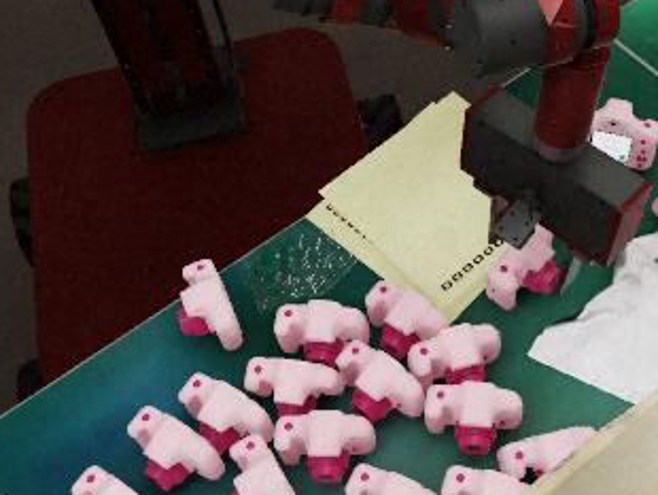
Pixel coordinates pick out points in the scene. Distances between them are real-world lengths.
What is the direct line distance between the spot at <179, 158> and the spot at <211, 283>? Tell me briefly.
Looks like 2.4 ft.
What is the distance between the camera and the spot at <304, 311>? Tell me briefly.
Somewhere near 2.9 ft.
Which is farther from the spot the photo was taken from, the spot at <81, 353> or the spot at <211, 283>? Tell me briefly.
The spot at <81, 353>, I'd say.
I want to know how far the spot at <268, 198> is from the camera. Tell me briefly.
It's 5.1 ft away.
What is the Euclidean distance between the spot at <304, 311> and the spot at <629, 54>? Tell me briefly.
They're about 1.6 ft apart.
Is the spot at <128, 262> nearer the camera than the spot at <629, 54>, or is it the reverse? Tell me briefly.
The spot at <629, 54>, it seems.
Work out how far the spot at <179, 158> is from the camera's viewpoint. Tell me briefly.
Somewhere near 5.3 ft.
Find the real distance, not the image one, between the spot at <81, 353> and the spot at <268, 198>. Tell me briefly.
The distance is about 1.2 ft.
